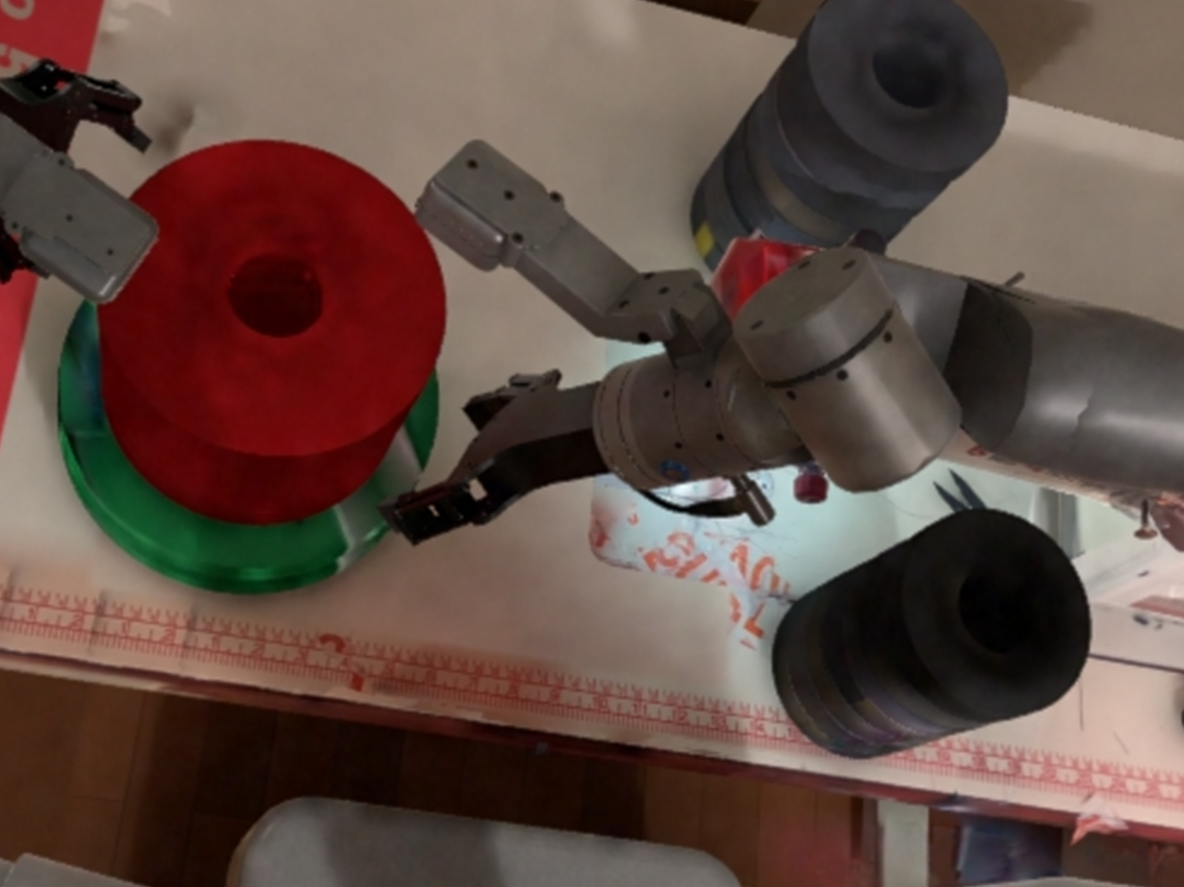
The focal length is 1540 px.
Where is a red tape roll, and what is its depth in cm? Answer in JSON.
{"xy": [264, 377], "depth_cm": 74.5}
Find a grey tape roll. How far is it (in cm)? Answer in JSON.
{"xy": [837, 141], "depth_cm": 86.6}
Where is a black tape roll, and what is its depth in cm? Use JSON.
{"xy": [970, 627], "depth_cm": 89.0}
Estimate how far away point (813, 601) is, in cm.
93.2
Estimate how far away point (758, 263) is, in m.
0.796
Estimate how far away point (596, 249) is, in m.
0.635
